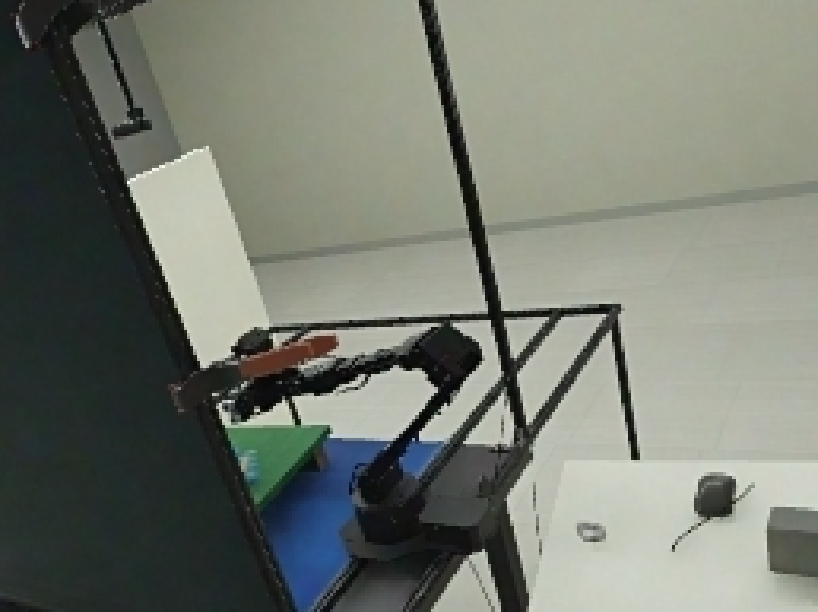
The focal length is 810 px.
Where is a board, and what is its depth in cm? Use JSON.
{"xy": [274, 464], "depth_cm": 173.1}
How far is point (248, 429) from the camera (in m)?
1.93
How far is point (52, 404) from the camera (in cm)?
114.8
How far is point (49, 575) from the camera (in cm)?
146.6
